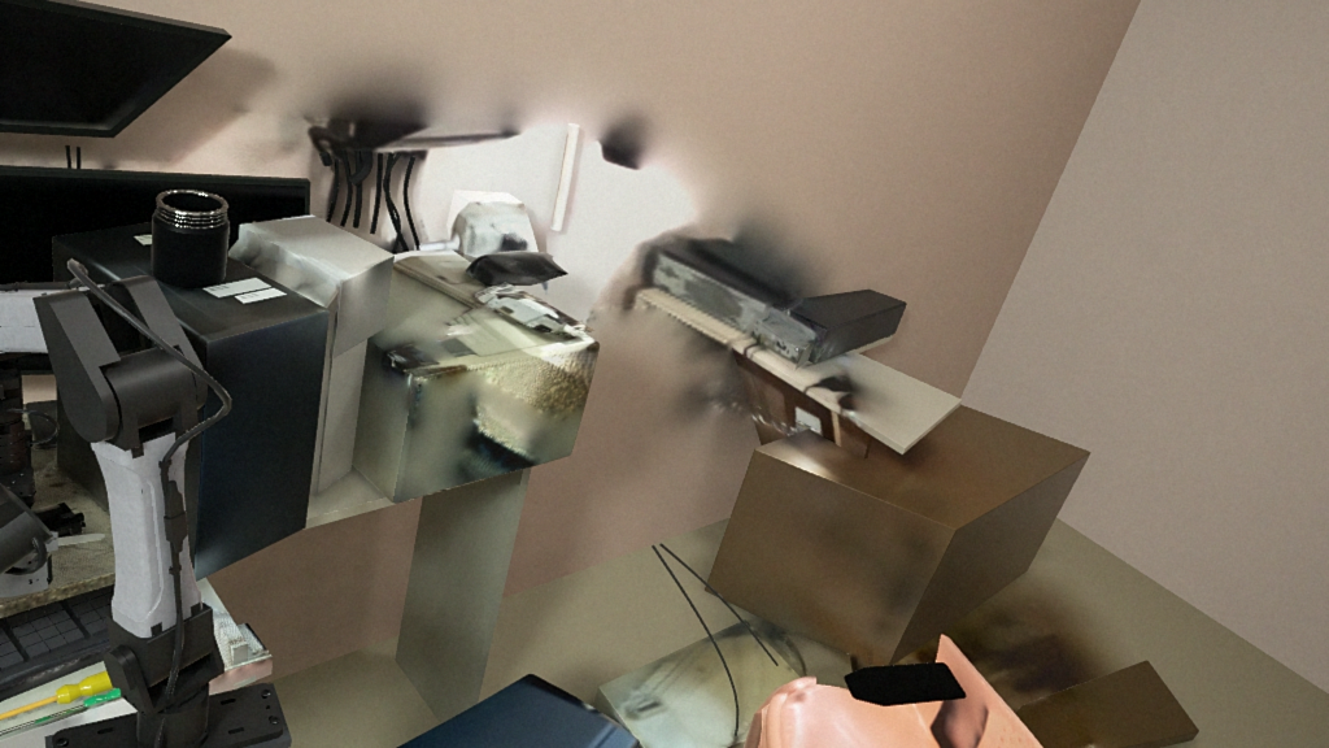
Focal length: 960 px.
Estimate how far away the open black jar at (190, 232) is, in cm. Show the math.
True size ~ 11.4 cm
Edge pixels: (190, 189), (190, 287)
Apparent size = 287 - 189 = 98 px
Depth = focal length * true size / apparent size = 960 * 11.4 / 98 = 111.7 cm
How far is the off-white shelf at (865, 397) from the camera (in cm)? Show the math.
True size ~ 56.0 cm
Edge pixels: (747, 400), (952, 395)
Apparent size = sqrt((952 - 747)**2 + (400 - 395)**2) = 205 px
Depth = focal length * true size / apparent size = 960 * 56.0 / 205 = 262.2 cm
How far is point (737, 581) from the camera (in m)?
2.608
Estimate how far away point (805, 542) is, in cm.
249.4
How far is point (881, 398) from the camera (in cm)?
247.9
